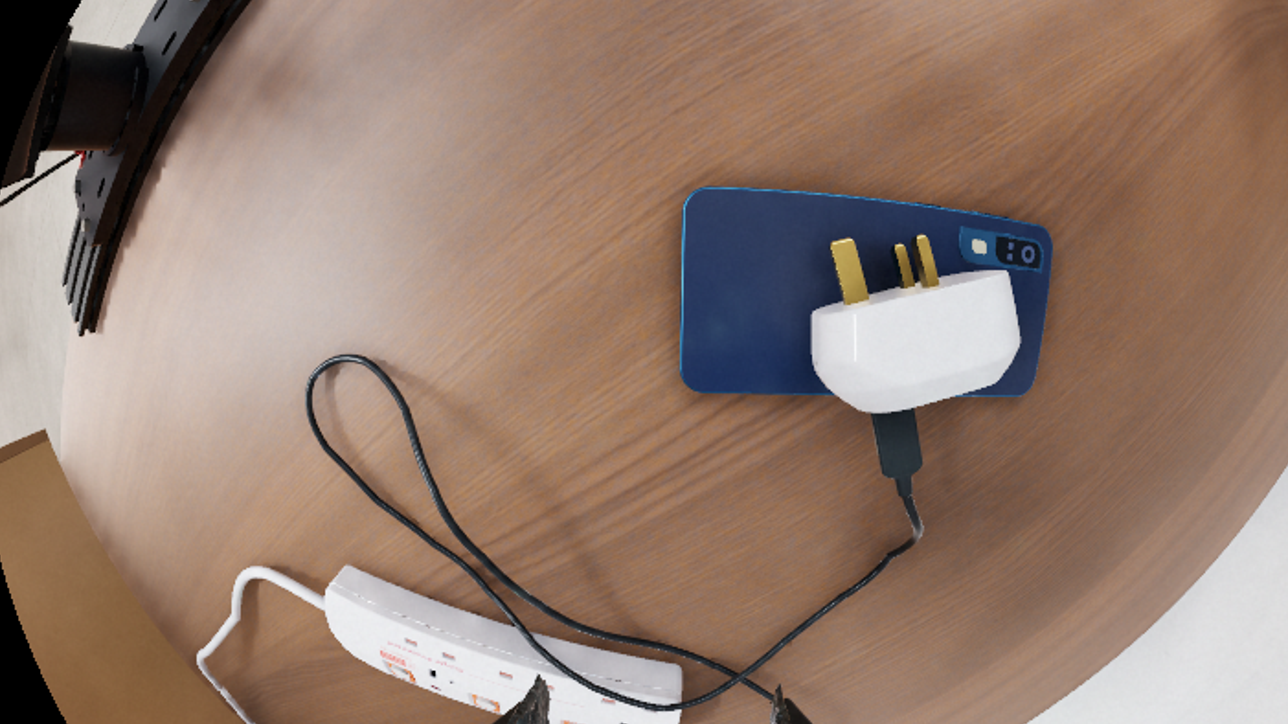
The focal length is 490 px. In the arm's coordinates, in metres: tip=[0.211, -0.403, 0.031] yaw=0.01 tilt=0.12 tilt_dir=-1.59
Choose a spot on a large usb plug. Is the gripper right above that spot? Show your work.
Large usb plug: pixel (897, 430)
Going straight down, the gripper lands at: (672, 498)
Error right in the picture: about 0.078 m
Error up in the picture: about 0.046 m
Picture right, in the arm's axes = (cos(yaw), sin(yaw)) = (cos(0.01), sin(0.01)) = (1.000, 0.010)
Picture up, in the arm's axes = (-sin(yaw), cos(yaw)) = (-0.010, 1.000)
Move = error right * picture right + error up * picture up = 0.078 * (1.000, 0.010) + 0.046 * (-0.010, 1.000) = (0.078, 0.047) m
Goal = tip + move = (0.211, -0.403) + (0.078, 0.047) = (0.289, -0.356) m
Length of the move = sqrt(0.078^2 + 0.047^2) = 0.091 m
Lined up (within 0.02 m)? 0.091 >= 0.02, so no
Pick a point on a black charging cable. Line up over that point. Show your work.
Black charging cable: pixel (500, 577)
Going straight down, the gripper lands at: (672, 498)
Error right in the picture: about -0.070 m
Error up in the picture: about -0.023 m
Picture right, in the arm's axes = (cos(yaw), sin(yaw)) = (cos(0.01), sin(0.01)) = (1.000, 0.010)
Picture up, in the arm's axes = (-sin(yaw), cos(yaw)) = (-0.010, 1.000)
Move = error right * picture right + error up * picture up = -0.070 * (1.000, 0.010) + (-0.023) * (-0.010, 1.000) = (-0.070, -0.024) m
Goal = tip + move = (0.211, -0.403) + (-0.070, -0.024) = (0.141, -0.427) m
Length of the move = sqrt((-0.070)^2 + (-0.024)^2) = 0.074 m
Already lined up (within 0.02 m)? 0.074 >= 0.02, so no
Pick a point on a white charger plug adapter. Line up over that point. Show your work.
White charger plug adapter: pixel (926, 329)
Going straight down, the gripper lands at: (672, 498)
Error right in the picture: about 0.074 m
Error up in the picture: about 0.085 m
Picture right, in the arm's axes = (cos(yaw), sin(yaw)) = (cos(0.01), sin(0.01)) = (1.000, 0.010)
Picture up, in the arm's axes = (-sin(yaw), cos(yaw)) = (-0.010, 1.000)
Move = error right * picture right + error up * picture up = 0.074 * (1.000, 0.010) + 0.085 * (-0.010, 1.000) = (0.073, 0.086) m
Goal = tip + move = (0.211, -0.403) + (0.073, 0.086) = (0.284, -0.317) m
Length of the move = sqrt(0.073^2 + 0.086^2) = 0.113 m
Already lined up (within 0.02 m)? 0.113 >= 0.02, so no
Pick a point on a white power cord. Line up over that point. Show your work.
White power cord: pixel (309, 598)
Going straight down, the gripper lands at: (672, 498)
Error right in the picture: about -0.221 m
Error up in the picture: about -0.080 m
Picture right, in the arm's axes = (cos(yaw), sin(yaw)) = (cos(0.01), sin(0.01)) = (1.000, 0.010)
Picture up, in the arm's axes = (-sin(yaw), cos(yaw)) = (-0.010, 1.000)
Move = error right * picture right + error up * picture up = -0.221 * (1.000, 0.010) + (-0.080) * (-0.010, 1.000) = (-0.220, -0.082) m
Goal = tip + move = (0.211, -0.403) + (-0.220, -0.082) = (-0.009, -0.485) m
Length of the move = sqrt((-0.220)^2 + (-0.082)^2) = 0.235 m
Already lined up (within 0.02 m)? 0.235 >= 0.02, so no
